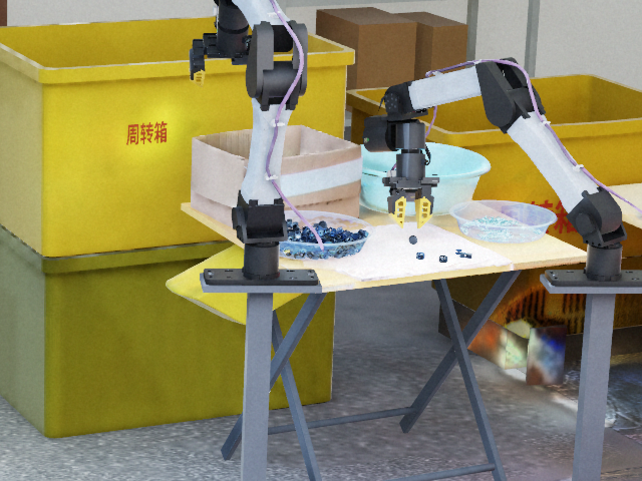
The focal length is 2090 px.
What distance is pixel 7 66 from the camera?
439.5 cm

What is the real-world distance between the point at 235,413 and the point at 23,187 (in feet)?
2.29

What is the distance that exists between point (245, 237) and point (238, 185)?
0.40 m

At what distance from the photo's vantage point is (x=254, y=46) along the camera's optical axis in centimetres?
351.4

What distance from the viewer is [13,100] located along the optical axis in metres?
4.38

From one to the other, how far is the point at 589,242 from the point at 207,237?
1030 millimetres

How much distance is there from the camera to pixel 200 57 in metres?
3.81

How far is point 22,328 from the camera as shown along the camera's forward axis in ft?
14.73

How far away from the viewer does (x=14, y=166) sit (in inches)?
173.83

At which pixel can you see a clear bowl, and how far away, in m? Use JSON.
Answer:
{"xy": [332, 216], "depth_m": 4.047}

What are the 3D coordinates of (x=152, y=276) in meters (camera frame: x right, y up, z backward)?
(-0.356, -0.076, -4.427)

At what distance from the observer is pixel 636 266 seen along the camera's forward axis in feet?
16.26

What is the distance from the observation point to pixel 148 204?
437.9 cm

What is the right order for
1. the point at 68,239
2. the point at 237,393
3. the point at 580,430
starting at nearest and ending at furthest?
the point at 580,430 < the point at 68,239 < the point at 237,393

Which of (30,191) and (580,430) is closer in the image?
(580,430)

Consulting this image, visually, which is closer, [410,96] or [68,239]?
[410,96]

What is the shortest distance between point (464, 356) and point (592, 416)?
19.15 inches

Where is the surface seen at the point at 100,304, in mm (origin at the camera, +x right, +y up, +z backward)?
(-463, -134, -4387)
